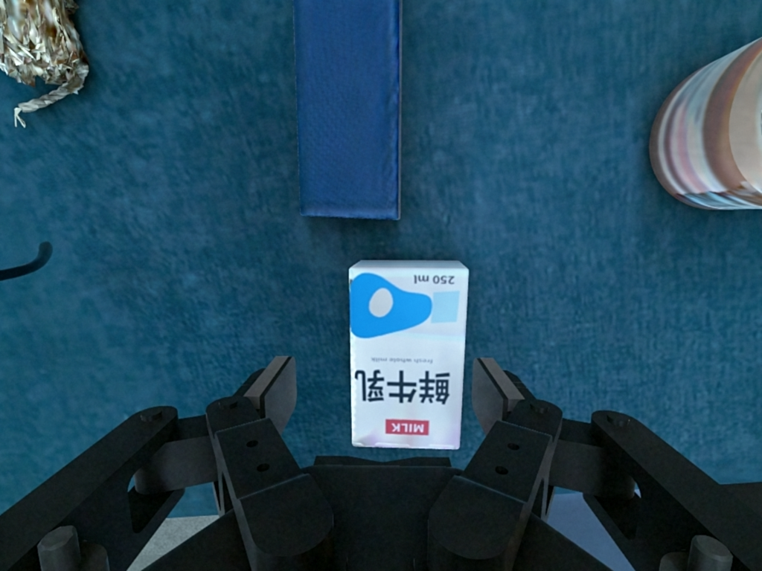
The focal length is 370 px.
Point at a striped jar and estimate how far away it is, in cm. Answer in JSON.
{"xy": [684, 125], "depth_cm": 18.4}
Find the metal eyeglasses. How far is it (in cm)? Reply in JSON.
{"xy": [31, 265], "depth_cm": 12.1}
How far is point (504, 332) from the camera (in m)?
0.238
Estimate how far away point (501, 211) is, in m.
0.226
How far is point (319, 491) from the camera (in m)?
0.062
